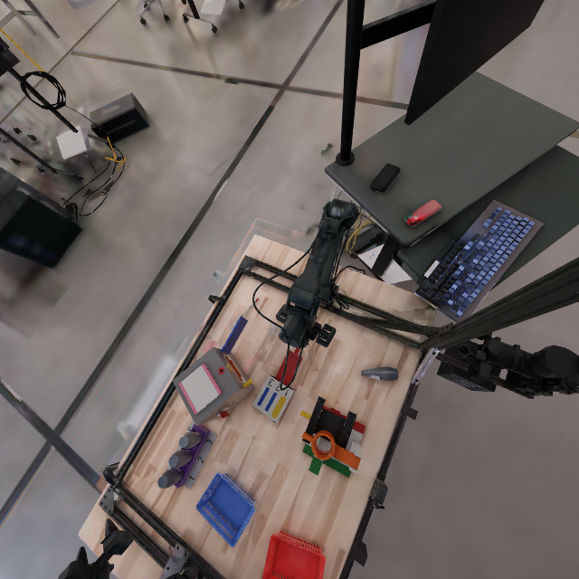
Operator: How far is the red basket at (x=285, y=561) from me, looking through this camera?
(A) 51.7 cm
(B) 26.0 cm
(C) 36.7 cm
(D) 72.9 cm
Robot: D
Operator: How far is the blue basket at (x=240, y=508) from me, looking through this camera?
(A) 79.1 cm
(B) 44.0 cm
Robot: A
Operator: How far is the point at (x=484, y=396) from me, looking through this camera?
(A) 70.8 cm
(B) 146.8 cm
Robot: B
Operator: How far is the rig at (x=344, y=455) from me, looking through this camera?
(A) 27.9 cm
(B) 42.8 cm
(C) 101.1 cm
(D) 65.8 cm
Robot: D
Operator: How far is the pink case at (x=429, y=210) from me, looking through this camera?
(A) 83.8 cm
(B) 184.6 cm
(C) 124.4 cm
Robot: A
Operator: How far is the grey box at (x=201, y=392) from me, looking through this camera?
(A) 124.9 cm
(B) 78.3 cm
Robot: B
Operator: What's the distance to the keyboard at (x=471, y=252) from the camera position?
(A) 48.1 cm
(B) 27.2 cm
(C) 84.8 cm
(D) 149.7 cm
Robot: C
